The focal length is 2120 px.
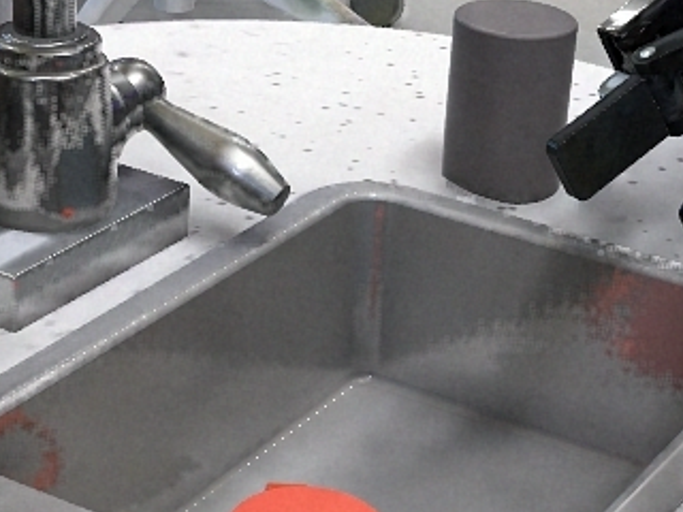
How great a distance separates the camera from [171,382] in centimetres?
65.2

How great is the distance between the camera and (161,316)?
64.1cm

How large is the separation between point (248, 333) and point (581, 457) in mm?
122

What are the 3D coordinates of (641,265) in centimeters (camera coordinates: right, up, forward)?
(9.8, -0.3, 69.2)

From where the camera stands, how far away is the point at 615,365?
0.703m

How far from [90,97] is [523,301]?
0.559ft

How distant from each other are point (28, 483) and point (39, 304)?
6.2cm

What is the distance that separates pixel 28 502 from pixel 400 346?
23.1 centimetres

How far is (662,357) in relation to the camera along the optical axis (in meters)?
0.694

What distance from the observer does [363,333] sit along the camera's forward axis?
0.747m

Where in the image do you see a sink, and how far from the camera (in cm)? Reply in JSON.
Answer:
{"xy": [534, 365], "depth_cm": 71.9}

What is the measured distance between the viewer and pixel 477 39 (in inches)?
28.28

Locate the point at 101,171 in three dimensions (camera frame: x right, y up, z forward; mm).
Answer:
(-73, 26, 648)

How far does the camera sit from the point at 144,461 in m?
0.645

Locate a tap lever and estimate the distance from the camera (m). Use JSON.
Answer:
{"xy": [212, 156], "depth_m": 0.674}

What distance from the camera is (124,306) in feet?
2.115
